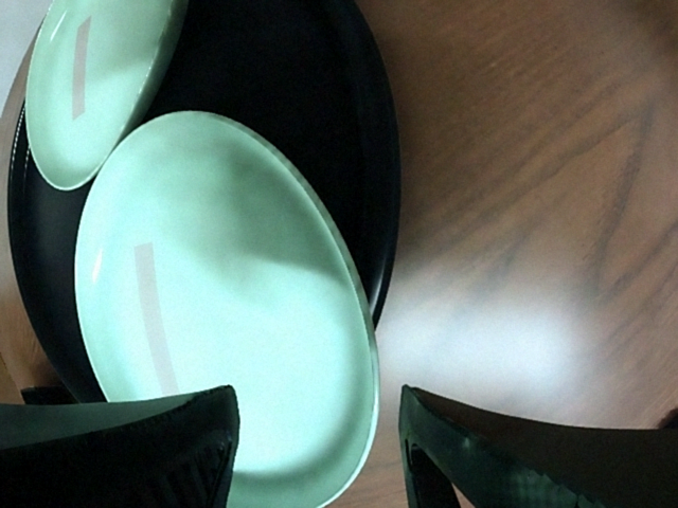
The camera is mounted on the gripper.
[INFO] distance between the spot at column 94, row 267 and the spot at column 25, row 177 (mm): 188
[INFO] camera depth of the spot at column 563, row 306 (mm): 101
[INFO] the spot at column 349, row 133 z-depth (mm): 105
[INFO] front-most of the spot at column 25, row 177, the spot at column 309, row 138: spot at column 309, row 138
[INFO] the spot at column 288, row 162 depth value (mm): 74
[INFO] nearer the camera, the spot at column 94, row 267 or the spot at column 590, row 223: spot at column 590, row 223
